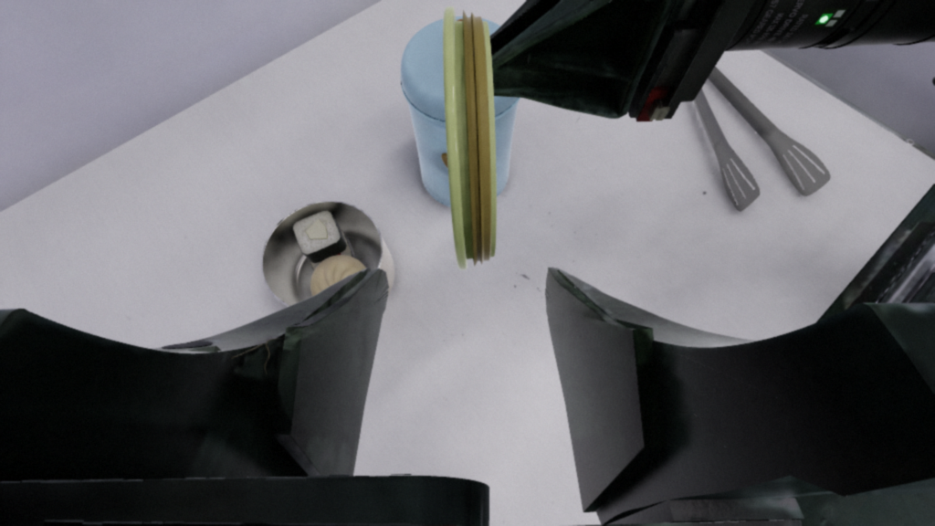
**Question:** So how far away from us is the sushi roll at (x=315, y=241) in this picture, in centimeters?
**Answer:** 39.7 centimeters

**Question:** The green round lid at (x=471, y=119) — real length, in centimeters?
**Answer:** 9.7 centimeters

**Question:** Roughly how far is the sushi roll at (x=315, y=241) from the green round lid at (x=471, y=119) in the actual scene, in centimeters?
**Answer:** 30.1 centimeters

